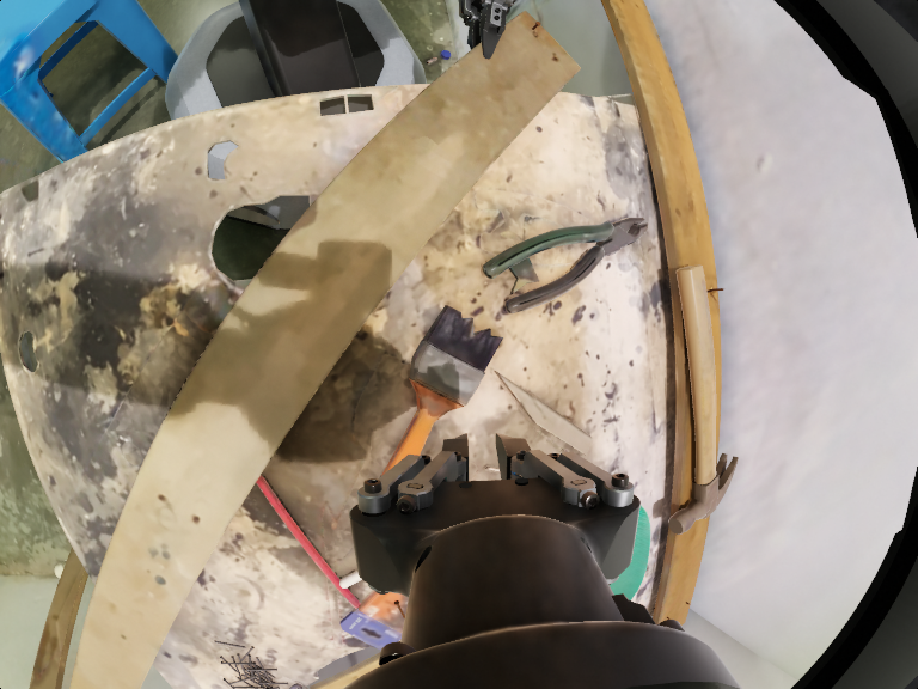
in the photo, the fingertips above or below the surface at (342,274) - below
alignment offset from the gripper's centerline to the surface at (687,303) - right by 8.7 in; up by 3.5 in
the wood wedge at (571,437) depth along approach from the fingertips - 5.7 in
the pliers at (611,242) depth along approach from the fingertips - 5.5 in
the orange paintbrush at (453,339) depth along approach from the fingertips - 3.7 in
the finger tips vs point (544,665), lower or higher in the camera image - higher
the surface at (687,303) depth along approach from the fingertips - 5.4 in
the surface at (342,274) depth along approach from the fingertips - 1.8 in
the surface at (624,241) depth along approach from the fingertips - 5.7 in
